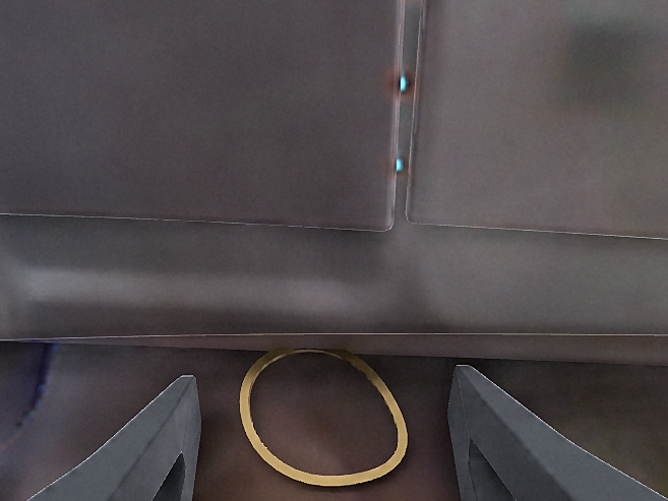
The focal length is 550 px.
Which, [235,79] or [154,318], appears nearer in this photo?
[235,79]

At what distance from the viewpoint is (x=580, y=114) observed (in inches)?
3.09

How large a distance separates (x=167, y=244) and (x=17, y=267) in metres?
0.030

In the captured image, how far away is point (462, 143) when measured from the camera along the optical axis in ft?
0.269

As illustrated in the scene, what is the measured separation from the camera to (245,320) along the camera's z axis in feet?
0.336

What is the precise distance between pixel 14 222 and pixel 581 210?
0.095 meters

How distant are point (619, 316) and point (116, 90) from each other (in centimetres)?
9.1

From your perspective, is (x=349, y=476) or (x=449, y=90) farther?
(x=349, y=476)

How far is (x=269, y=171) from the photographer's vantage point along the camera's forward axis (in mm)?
87

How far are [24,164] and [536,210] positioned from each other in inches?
3.25

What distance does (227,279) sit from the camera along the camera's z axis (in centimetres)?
9.9

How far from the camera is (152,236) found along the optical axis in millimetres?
96

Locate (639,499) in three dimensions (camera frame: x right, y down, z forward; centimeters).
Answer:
(3.5, 2.9, 6.3)

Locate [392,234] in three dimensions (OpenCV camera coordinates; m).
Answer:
(0.010, -0.003, 0.092)

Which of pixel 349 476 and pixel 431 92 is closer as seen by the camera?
pixel 431 92

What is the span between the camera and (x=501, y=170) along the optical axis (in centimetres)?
8.3

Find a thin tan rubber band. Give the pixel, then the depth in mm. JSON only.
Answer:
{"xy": [323, 481], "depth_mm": 108}

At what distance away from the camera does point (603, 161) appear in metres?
0.081
